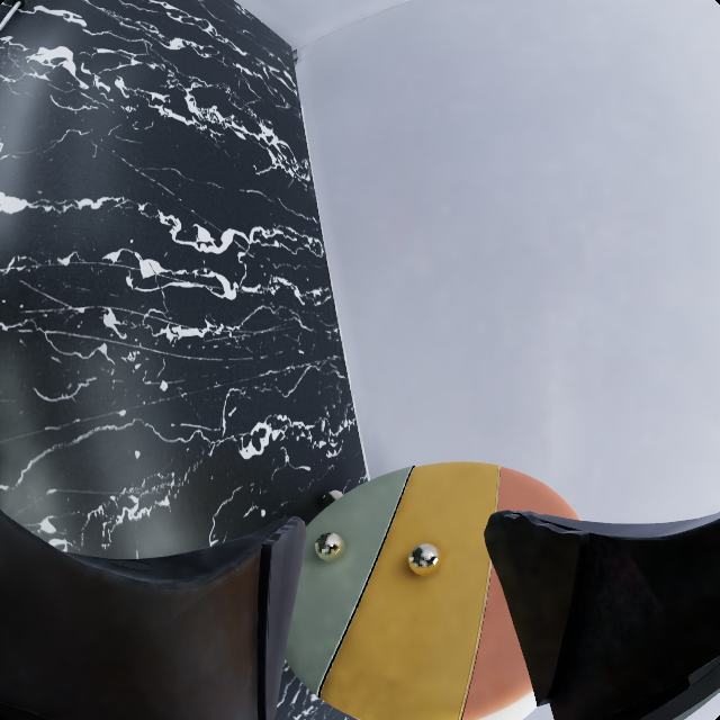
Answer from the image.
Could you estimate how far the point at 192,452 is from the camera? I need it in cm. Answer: Depth: 21.6 centimetres.
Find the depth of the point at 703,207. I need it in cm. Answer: About 23.9 centimetres.
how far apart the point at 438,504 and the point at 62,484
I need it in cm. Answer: I'd say 26.7 centimetres.
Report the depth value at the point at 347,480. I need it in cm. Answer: Maybe 39.7 centimetres.
